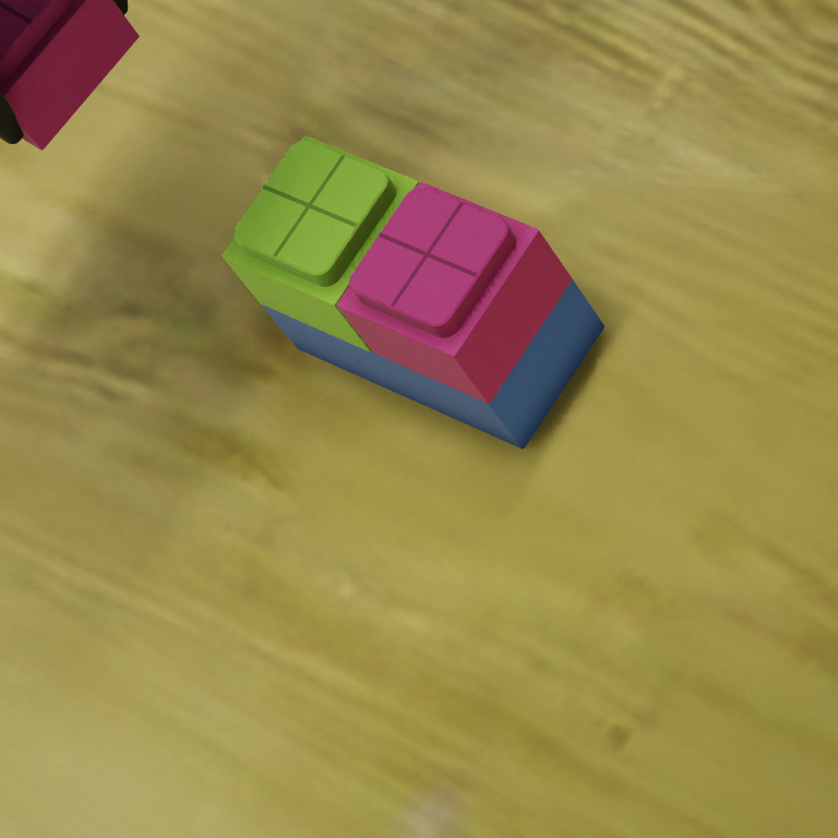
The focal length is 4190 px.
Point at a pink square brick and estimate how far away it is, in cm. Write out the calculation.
Position in the image: (414, 288)
Edges: (376, 238), (531, 341)
Size in the image = sqrt((531 - 376)**2 + (341 - 238)**2) = 186 px
Actual size ~ 3.8 cm
Distance from the camera = focal length * actual size / size in the image = 4190 * 3.8 / 186 = 85.6 cm
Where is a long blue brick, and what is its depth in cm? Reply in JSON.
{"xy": [539, 369], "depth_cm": 85.4}
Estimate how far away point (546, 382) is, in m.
0.86
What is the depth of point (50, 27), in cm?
85.1
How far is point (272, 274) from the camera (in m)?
0.86
